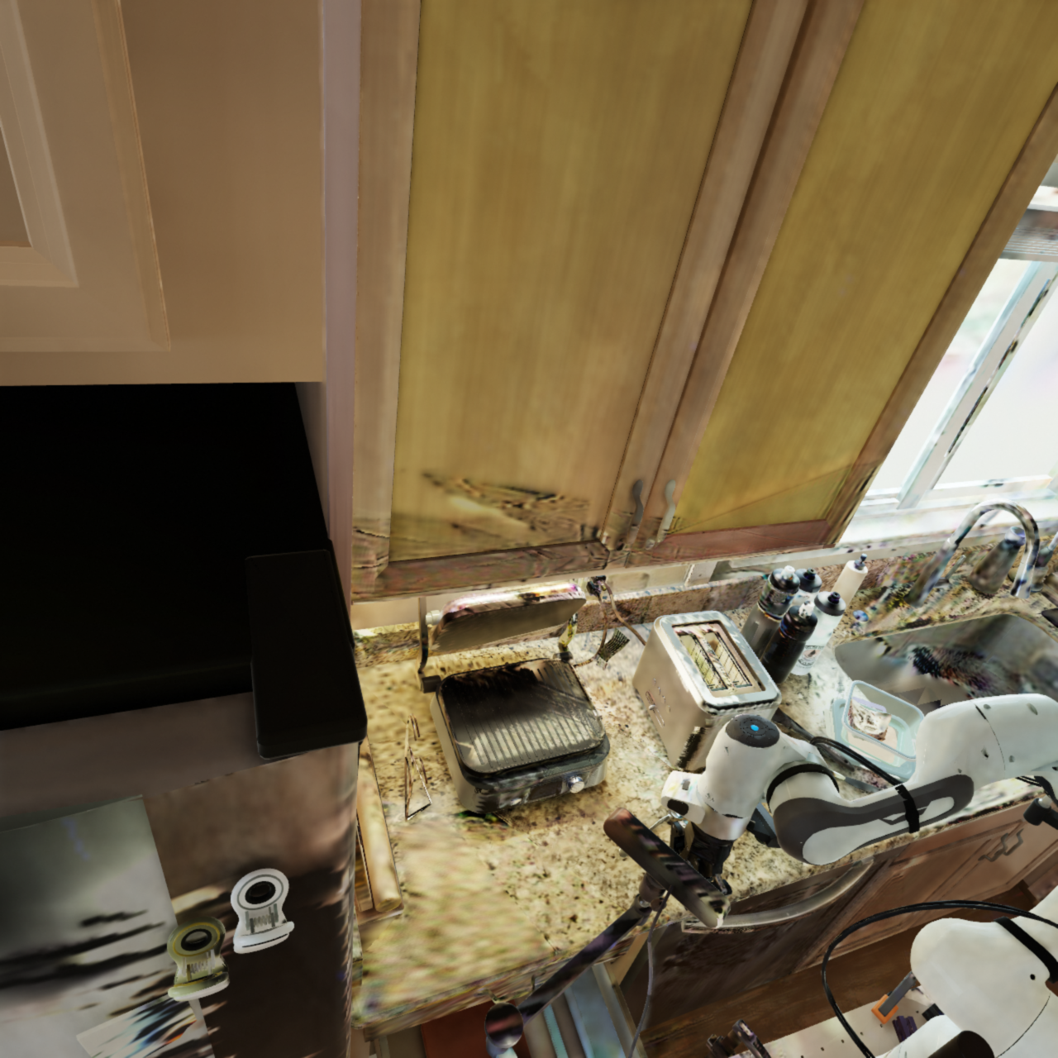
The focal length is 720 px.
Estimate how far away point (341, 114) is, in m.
0.36
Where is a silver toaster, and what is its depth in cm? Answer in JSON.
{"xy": [682, 650], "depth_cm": 142.2}
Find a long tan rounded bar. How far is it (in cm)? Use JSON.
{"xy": [371, 807], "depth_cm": 120.4}
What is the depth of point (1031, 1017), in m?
0.83
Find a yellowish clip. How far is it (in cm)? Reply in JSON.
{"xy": [208, 968], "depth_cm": 46.4}
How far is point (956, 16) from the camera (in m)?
0.74
